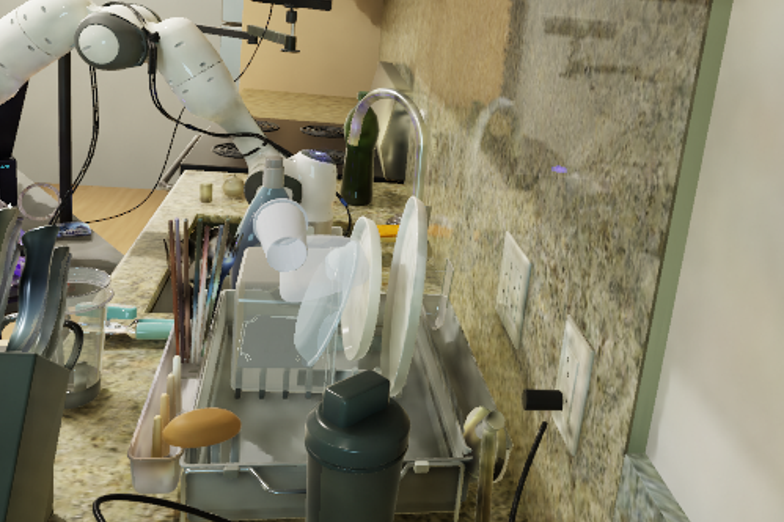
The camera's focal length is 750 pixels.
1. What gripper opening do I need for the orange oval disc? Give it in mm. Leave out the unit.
39
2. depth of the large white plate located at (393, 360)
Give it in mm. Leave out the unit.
1002
